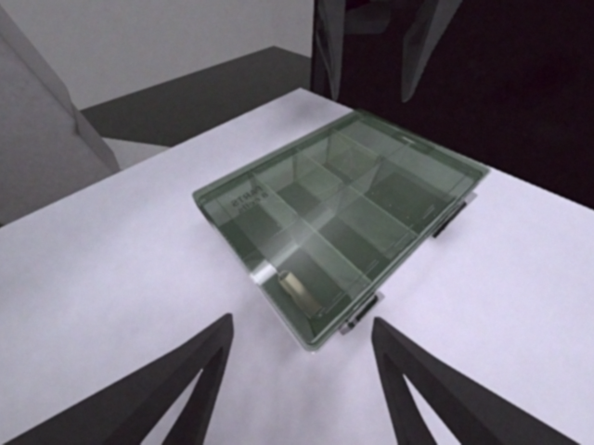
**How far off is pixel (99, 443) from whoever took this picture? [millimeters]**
Roughly 38 millimeters

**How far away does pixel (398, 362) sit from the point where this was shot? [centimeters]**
Roughly 7.6 centimeters

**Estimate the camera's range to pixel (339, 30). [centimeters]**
Roughly 18.0 centimeters

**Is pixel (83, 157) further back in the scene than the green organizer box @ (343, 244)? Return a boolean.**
True

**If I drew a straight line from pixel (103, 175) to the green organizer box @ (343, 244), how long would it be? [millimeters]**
Roughly 420 millimeters

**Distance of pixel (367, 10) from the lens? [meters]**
Roughly 0.208 meters

